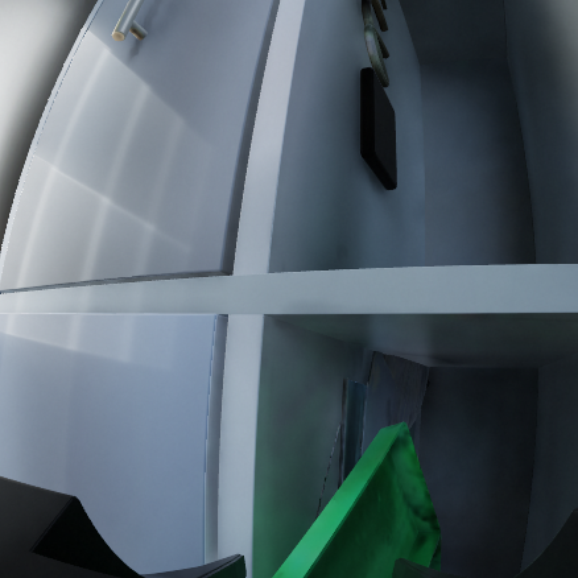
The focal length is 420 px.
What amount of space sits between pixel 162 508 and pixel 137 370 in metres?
0.072

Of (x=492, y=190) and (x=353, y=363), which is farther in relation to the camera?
(x=492, y=190)

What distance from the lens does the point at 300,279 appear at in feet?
0.588

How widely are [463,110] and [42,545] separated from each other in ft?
2.472

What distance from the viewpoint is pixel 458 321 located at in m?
0.163

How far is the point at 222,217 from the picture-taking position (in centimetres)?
20.4

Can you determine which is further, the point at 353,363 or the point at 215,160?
the point at 353,363

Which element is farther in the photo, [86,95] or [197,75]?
[86,95]

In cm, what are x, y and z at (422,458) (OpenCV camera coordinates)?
(18.7, 24.1, 53.9)

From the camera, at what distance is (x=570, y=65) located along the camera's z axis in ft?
0.696

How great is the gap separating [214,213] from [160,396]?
0.095m

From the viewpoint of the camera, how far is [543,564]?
43 mm

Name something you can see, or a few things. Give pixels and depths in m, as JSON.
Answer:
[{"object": "black rectangular slab", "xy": [379, 118], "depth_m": 0.331}]

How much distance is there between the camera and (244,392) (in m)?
0.179

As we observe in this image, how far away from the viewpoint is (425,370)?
0.506 meters

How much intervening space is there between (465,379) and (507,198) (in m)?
0.281

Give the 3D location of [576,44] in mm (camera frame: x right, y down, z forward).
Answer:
(174, -160, 188)

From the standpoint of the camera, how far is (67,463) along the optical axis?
8.75 inches
